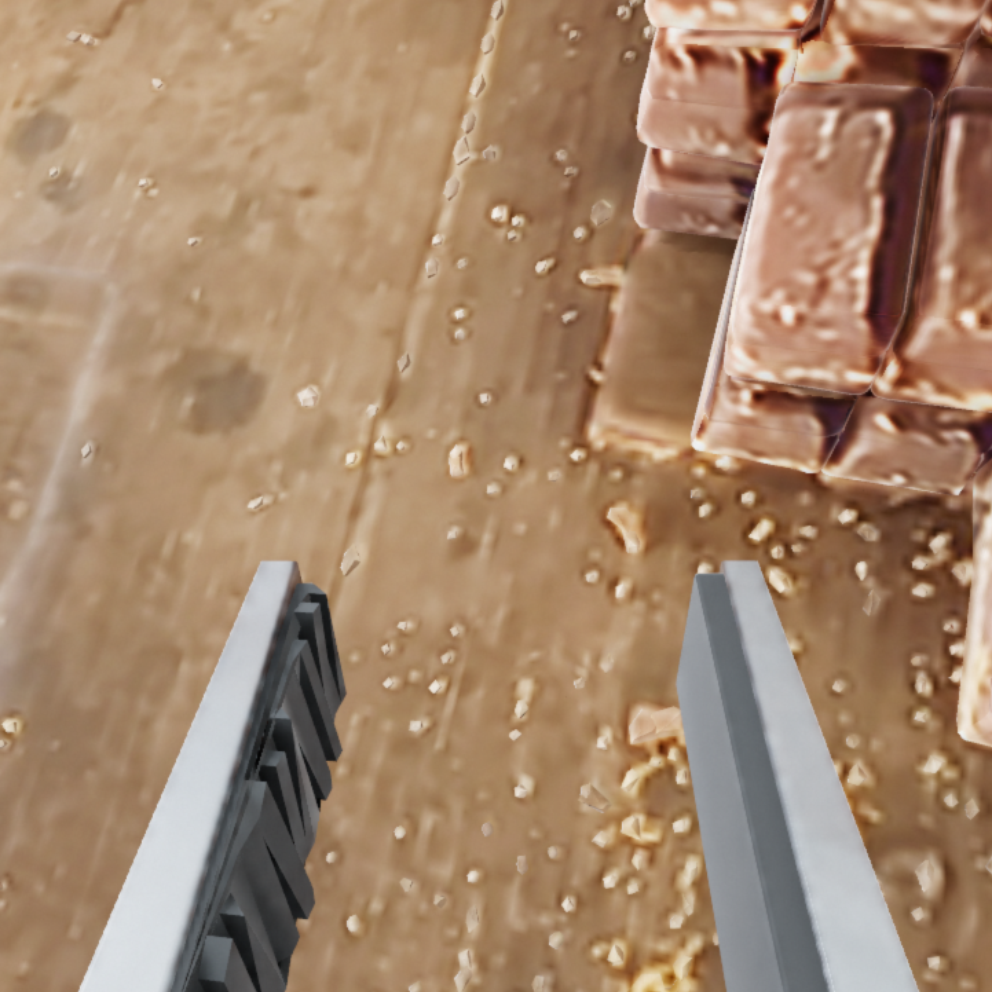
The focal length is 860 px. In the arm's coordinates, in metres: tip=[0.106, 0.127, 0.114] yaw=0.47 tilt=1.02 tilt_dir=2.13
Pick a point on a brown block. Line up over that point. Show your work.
Brown block: pixel (806, 251)
Where the gripper would land: (581, 713)
Error right in the picture ≈ 0.047 m
Error up in the picture ≈ 0.076 m
Picture right, in the arm's axes = (cos(yaw), sin(yaw)) = (cos(0.47), sin(0.47)) = (0.892, 0.453)
Picture up, in the arm's axes = (-sin(yaw), cos(yaw)) = (-0.453, 0.892)
Move = error right × picture right + error up × picture up = 0.047 × (0.892, 0.453) + 0.076 × (-0.453, 0.892) = (0.007, 0.089) m
Target = tip + move = (0.106, 0.127) + (0.007, 0.089) = (0.113, 0.216) m
Distance to move = √(0.007² + 0.089²) = 0.089 m
Lined up to begin with (within 0.02 m)? 0.089 ≥ 0.02, so no
